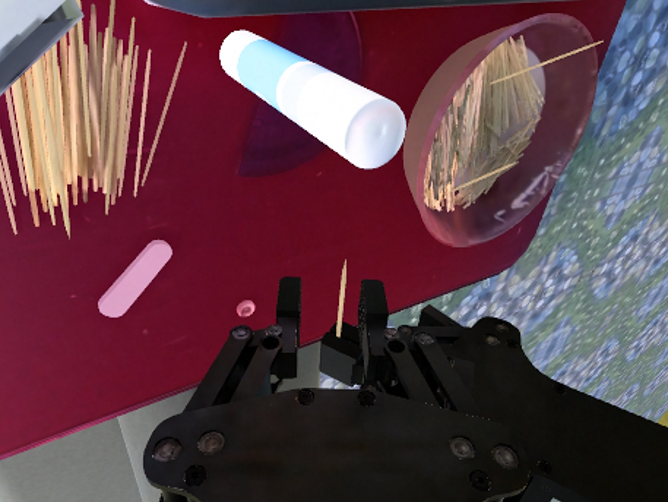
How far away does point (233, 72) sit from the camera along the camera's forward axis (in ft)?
0.622

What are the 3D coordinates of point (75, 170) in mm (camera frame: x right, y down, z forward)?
(-108, -34, 188)

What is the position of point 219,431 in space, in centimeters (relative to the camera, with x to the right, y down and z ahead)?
(-2.8, 4.4, 11.1)

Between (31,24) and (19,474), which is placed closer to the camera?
(31,24)

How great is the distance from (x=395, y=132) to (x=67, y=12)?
3.34 inches

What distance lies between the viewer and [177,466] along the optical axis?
0.103 m

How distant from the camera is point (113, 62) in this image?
17.5 cm

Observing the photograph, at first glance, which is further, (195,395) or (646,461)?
(646,461)

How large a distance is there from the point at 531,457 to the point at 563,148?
0.796ft

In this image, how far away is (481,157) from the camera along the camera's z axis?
0.316 meters

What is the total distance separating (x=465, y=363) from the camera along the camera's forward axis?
5.55 inches

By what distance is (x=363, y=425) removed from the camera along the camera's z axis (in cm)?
11.5

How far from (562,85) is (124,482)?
0.717 m

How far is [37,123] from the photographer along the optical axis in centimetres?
17.1

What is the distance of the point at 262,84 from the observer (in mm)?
167

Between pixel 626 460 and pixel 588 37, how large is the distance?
22.8cm

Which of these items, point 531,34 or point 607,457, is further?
point 531,34

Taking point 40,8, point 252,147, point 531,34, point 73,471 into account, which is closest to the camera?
point 40,8

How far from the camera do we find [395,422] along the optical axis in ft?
0.381

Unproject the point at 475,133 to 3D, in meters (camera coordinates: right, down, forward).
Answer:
(0.089, -0.074, 0.290)

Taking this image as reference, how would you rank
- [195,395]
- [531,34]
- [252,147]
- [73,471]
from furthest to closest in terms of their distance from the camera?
[73,471] > [531,34] > [252,147] > [195,395]

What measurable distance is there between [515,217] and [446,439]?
0.255 metres

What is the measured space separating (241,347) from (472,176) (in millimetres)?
236
